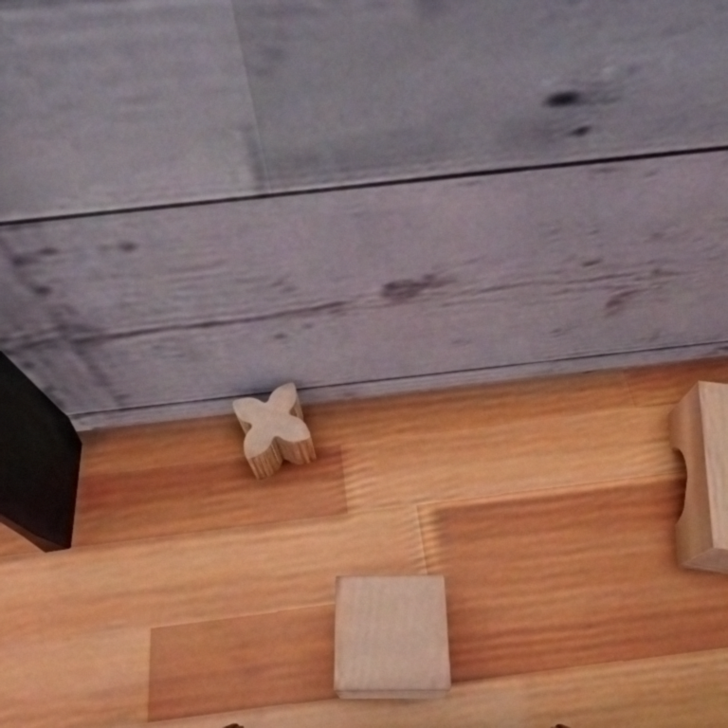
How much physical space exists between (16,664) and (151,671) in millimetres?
47

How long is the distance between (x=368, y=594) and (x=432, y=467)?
85mm

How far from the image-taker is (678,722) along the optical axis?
0.212m

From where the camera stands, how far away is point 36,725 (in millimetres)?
217

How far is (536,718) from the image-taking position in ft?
0.702

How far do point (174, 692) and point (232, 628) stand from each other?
2.6cm

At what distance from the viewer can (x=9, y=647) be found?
228 millimetres

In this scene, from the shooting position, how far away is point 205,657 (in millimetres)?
225

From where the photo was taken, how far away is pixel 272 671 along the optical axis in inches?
8.77

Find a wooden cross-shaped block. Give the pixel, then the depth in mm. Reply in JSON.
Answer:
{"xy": [274, 428], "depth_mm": 238}

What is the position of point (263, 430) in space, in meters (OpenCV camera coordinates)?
(-0.036, 0.024, 0.238)

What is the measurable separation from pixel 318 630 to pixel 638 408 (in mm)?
151

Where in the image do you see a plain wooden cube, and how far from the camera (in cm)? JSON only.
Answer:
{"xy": [398, 655], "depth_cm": 17.0}

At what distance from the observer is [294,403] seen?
0.798 feet

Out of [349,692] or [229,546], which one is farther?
[229,546]

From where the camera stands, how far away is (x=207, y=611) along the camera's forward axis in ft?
0.762

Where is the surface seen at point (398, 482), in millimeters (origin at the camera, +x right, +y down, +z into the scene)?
(13, 45, 253)

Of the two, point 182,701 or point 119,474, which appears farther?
point 119,474

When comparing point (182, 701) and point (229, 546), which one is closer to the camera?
point (182, 701)
